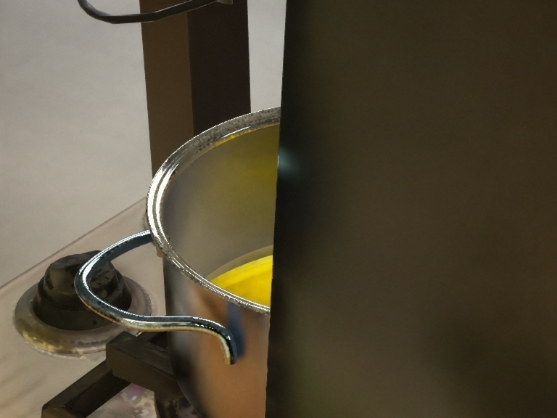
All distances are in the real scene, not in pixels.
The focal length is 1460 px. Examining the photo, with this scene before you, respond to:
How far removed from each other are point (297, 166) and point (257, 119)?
0.612 ft

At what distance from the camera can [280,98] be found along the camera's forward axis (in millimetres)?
1956

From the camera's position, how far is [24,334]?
0.529m

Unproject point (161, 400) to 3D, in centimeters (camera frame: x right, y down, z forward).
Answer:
(-3.9, 6.3, 48.3)

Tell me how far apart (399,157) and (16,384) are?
0.835 feet

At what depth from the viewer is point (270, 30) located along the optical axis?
213.8cm

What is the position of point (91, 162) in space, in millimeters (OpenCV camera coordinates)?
(-230, -57, 1806)

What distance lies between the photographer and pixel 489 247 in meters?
0.287

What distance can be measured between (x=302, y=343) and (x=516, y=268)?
0.065 m

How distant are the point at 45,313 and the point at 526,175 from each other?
292 millimetres

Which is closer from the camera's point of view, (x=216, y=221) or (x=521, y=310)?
(x=521, y=310)

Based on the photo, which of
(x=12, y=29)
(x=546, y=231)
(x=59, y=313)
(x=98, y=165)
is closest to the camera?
(x=546, y=231)

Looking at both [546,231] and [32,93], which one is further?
[32,93]

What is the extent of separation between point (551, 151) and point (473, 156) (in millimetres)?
17

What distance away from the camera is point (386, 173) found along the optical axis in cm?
29.5

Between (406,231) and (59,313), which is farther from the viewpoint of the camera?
(59,313)

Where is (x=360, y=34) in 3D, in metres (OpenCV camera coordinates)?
(0.016, -0.034, 0.284)

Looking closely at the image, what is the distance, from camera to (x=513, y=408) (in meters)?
0.302

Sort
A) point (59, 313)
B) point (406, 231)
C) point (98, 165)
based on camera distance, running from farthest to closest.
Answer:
point (98, 165) > point (59, 313) > point (406, 231)

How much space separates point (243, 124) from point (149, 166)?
1.316m

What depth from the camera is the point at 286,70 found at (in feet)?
0.984

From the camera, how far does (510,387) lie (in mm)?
300

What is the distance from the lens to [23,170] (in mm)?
1788
